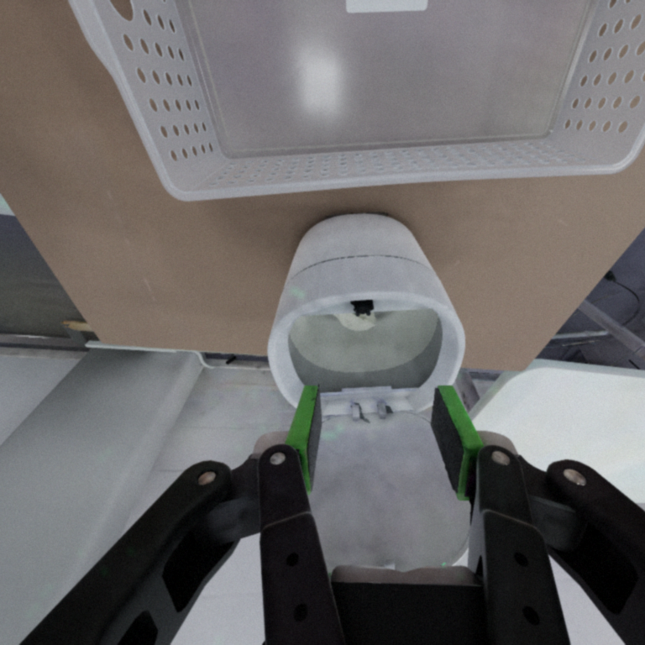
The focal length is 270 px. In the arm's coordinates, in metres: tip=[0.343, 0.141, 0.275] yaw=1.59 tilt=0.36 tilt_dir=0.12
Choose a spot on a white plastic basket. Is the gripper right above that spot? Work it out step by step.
White plastic basket: at (499, 69)
Spot straight below the gripper: (358, 245)
Error right in the image ≈ 0.099 m
Error up in the image ≈ 0.128 m
Image right, in the arm's axes = (cos(yaw), sin(yaw)) = (cos(1.59), sin(1.59)) = (-0.019, 1.000)
Image up, in the arm's axes = (-sin(yaw), cos(yaw)) = (-1.000, -0.019)
Move = error right × image right + error up × image up = 0.099 × (-0.019, 1.000) + 0.128 × (-1.000, -0.019) = (-0.130, 0.097) m
New position = tip + move = (0.343, 0.141) + (-0.130, 0.097) = (0.213, 0.238) m
Length of the move = √((-0.130)² + 0.097²) = 0.162 m
Lined up (within 0.02 m)? 0.162 ≥ 0.02, so no
